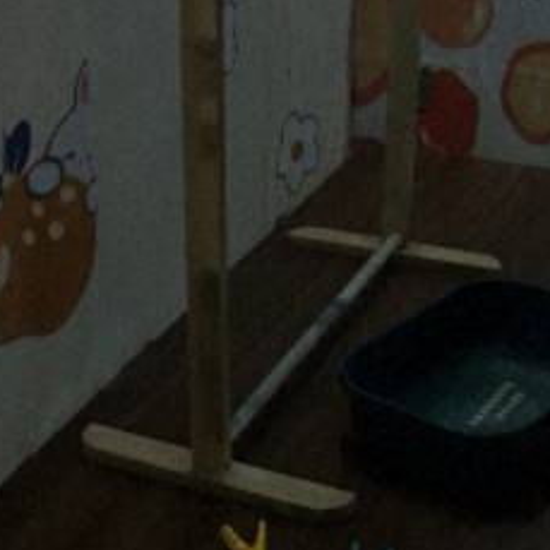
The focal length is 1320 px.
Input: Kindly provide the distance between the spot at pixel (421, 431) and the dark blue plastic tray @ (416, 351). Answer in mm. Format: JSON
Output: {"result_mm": 149}
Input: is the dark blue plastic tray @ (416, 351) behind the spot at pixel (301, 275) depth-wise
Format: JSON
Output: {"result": false}
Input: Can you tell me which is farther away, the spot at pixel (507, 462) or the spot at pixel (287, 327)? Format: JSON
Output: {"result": "spot at pixel (287, 327)"}
